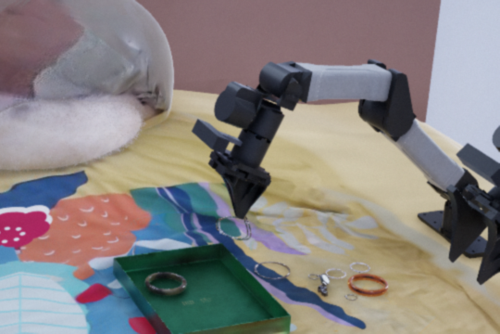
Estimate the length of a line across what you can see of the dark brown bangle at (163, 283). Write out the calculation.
Actual size ≈ 7.5 cm
Opposite edges: (144, 283), (186, 283)
Size in pixels = 186 − 144 = 42 px
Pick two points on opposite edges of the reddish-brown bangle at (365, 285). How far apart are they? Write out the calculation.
Actual size ≈ 7.6 cm
Opposite edges: (347, 285), (388, 285)
Size in pixels = 388 − 347 = 41 px
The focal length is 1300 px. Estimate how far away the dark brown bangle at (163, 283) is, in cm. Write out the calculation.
Distance from the camera = focal length × actual size / size in pixels = 1300 × 7.5 / 42 = 232.1 cm
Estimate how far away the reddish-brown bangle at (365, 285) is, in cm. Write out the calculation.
Distance from the camera = focal length × actual size / size in pixels = 1300 × 7.6 / 41 = 241.0 cm
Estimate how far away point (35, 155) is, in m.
2.534
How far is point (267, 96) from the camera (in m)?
2.242
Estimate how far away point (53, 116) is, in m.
2.551
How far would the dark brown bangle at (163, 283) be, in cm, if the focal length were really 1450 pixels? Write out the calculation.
Distance from the camera = focal length × actual size / size in pixels = 1450 × 7.5 / 42 = 258.9 cm
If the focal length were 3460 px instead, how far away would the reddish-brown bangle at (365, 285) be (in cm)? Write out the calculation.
Distance from the camera = focal length × actual size / size in pixels = 3460 × 7.6 / 41 = 641.4 cm
